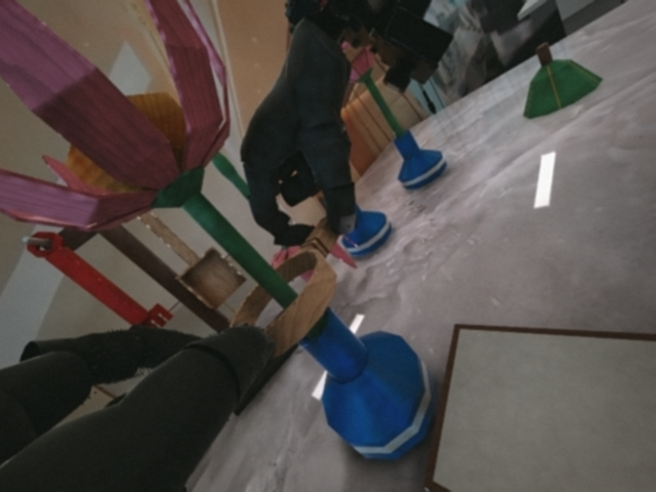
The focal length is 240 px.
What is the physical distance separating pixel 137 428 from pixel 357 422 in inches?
5.83

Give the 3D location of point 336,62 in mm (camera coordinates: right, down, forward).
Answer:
(4, -110, 145)

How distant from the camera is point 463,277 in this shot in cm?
25.0

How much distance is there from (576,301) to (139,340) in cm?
26.5

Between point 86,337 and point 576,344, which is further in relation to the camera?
point 576,344

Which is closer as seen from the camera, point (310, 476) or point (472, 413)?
point (472, 413)

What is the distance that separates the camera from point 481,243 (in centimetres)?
27.1

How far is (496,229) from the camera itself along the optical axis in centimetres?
27.4

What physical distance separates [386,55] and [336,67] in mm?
46

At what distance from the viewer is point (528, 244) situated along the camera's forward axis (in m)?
0.236

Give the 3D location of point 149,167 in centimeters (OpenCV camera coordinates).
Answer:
(-7.1, -3.1, 9.0)

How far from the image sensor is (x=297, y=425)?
0.754ft

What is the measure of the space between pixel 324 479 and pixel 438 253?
0.241 m

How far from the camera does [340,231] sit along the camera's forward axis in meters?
0.181

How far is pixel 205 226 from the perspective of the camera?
0.129 metres

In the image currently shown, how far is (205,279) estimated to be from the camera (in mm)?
299

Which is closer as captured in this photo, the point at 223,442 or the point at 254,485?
the point at 254,485
